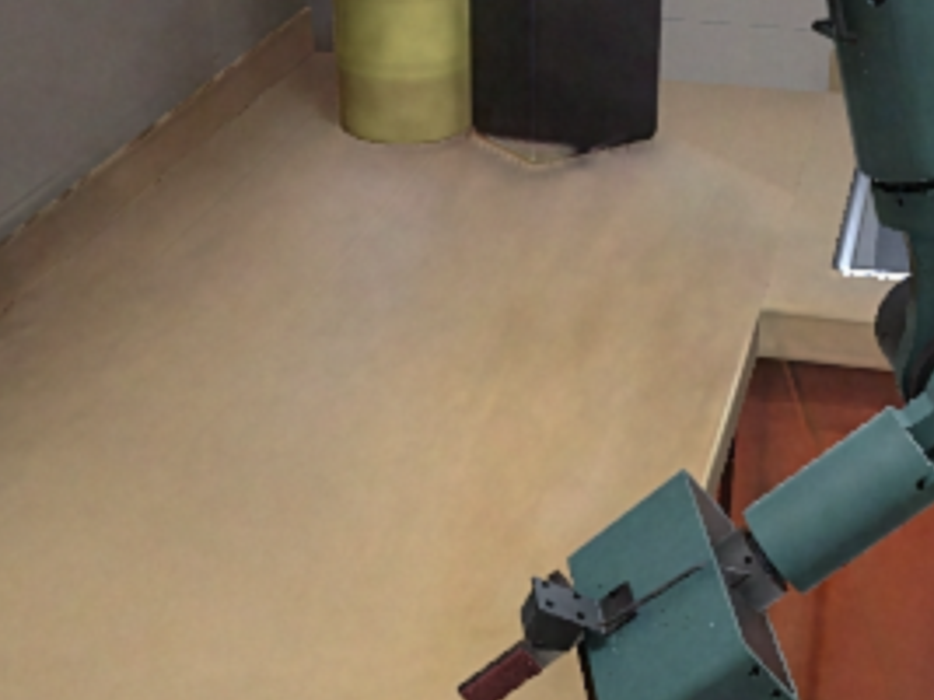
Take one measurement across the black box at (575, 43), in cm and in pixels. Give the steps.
Actual size ≈ 18.9 cm
Edge pixels: (468, 43), (661, 43)
Apparent size = 661 − 468 = 193 px
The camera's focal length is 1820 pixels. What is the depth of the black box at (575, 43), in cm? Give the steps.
Distance from the camera = focal length × actual size / apparent size = 1820 × 18.9 / 193 = 178.2 cm
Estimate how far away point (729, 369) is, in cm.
139.4
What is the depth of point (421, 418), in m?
1.316
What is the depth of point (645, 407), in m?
1.336
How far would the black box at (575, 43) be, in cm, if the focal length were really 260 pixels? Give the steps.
Distance from the camera = focal length × actual size / apparent size = 260 × 18.9 / 193 = 25.5 cm
